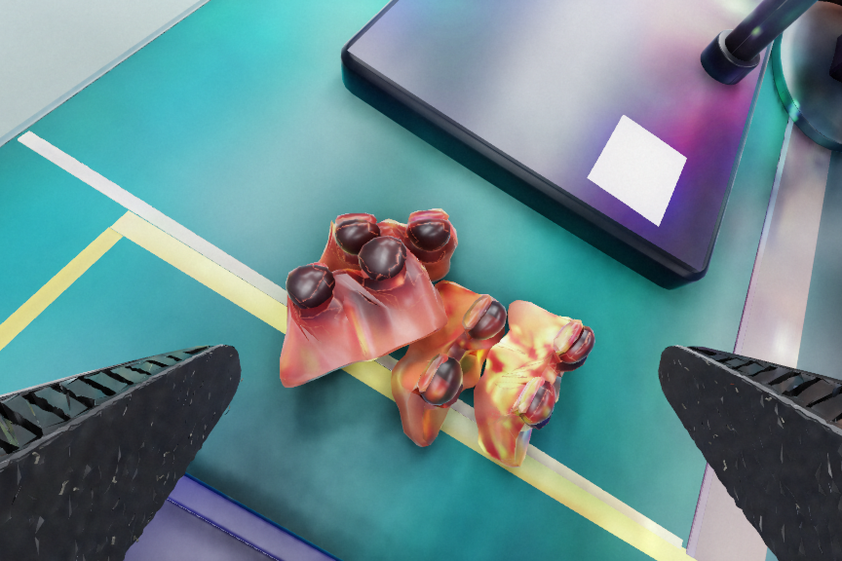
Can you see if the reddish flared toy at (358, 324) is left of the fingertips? yes
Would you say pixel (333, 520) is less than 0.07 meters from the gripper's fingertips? no
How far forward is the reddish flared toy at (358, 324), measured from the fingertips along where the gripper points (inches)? 1.9 inches from the fingertips.
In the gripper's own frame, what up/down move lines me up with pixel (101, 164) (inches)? Move 1.4 inches up.
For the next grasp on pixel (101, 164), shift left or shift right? Pixel (101, 164)? left.
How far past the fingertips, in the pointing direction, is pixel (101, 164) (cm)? 11.1 centimeters along the approach axis.
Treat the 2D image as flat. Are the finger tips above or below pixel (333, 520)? The finger tips appear above pixel (333, 520) in the 2D image.
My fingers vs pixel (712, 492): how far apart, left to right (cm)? About 13.8 centimeters right.
